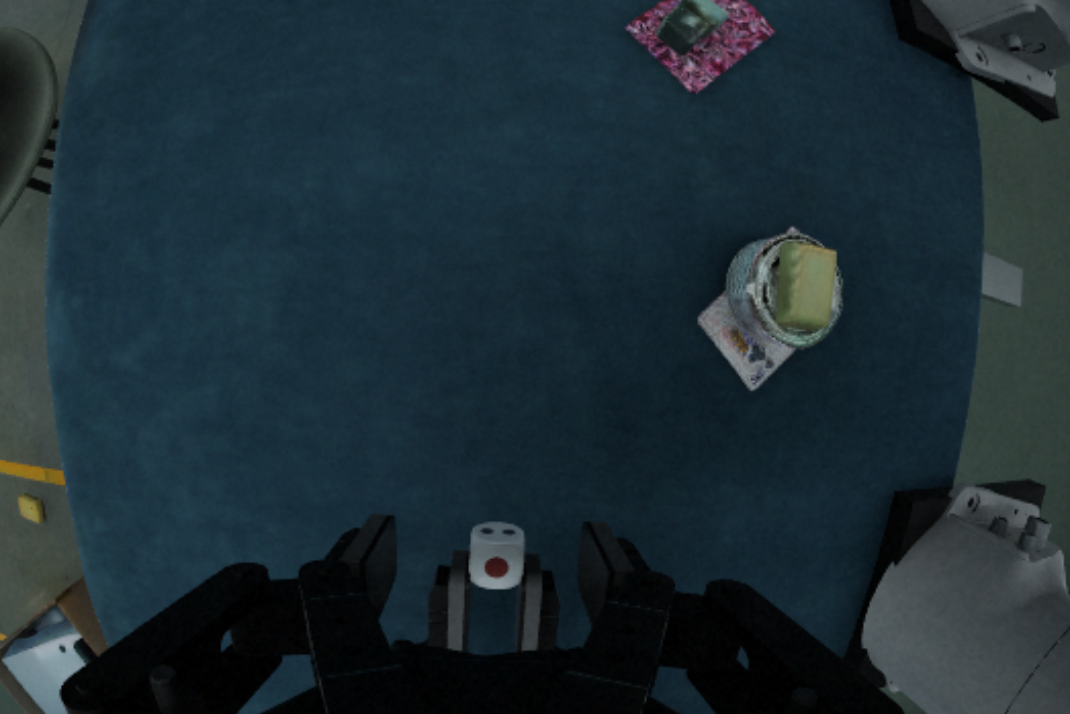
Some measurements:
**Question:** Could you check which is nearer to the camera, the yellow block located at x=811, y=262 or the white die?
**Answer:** the white die

